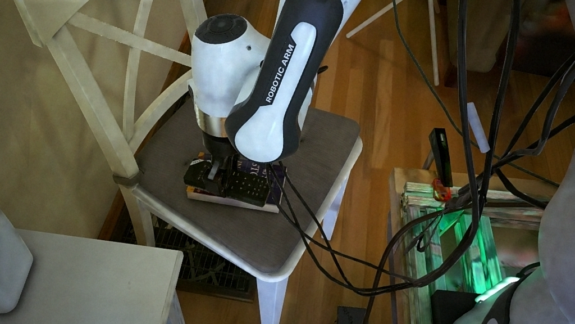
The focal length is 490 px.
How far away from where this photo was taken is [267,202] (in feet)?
3.209

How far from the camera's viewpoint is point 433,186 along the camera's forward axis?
2.258ft

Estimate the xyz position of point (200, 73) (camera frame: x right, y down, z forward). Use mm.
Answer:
(-119, -121, 666)

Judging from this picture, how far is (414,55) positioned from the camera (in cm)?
206.5

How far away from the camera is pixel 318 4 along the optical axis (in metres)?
0.488

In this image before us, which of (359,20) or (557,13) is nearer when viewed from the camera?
(557,13)

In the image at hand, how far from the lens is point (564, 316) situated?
34.9 cm

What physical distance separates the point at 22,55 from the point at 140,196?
354 millimetres

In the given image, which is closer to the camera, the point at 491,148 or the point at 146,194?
the point at 491,148

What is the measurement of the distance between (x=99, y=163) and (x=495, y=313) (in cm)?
118.1

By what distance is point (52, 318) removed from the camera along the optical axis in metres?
0.706

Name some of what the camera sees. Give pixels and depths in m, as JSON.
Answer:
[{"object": "white chair", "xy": [51, 28], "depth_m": 0.758}]

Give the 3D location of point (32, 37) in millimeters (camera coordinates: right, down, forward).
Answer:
(-387, -188, 739)

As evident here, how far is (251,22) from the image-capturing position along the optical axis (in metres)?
2.119

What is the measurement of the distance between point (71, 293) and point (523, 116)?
1746 millimetres

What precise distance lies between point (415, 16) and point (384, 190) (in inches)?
39.12

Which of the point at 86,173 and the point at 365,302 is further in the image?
the point at 365,302

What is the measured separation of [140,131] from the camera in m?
1.030
